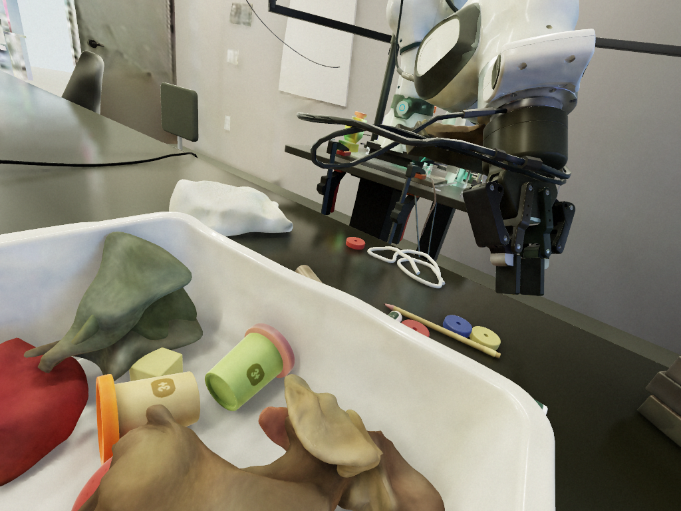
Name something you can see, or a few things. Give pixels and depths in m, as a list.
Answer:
- red rounded toy (40, 386): 0.202 m
- blue disc (452, 321): 0.418 m
- light green toy cup (256, 366): 0.250 m

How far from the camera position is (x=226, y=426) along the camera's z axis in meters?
0.241

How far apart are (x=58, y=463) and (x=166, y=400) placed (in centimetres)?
7.2

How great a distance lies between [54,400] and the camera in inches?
7.85

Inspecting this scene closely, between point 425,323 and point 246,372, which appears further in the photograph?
point 425,323

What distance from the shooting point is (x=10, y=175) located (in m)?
0.580

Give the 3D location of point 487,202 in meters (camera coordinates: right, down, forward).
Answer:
(0.131, -0.047, 0.278)

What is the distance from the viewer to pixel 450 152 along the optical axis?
1.226 ft

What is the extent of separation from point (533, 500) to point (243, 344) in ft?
0.692

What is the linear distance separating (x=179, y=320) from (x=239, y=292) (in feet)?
0.190

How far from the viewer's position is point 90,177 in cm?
65.3

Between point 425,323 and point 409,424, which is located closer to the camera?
point 409,424

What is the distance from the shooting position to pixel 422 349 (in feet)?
0.700

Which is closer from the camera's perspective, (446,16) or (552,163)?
(552,163)

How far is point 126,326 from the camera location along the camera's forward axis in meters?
0.245

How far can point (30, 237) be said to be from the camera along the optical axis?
0.231m

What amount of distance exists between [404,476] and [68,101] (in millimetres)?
1955

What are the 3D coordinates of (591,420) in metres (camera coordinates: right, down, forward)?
(0.260, 0.171, 0.325)
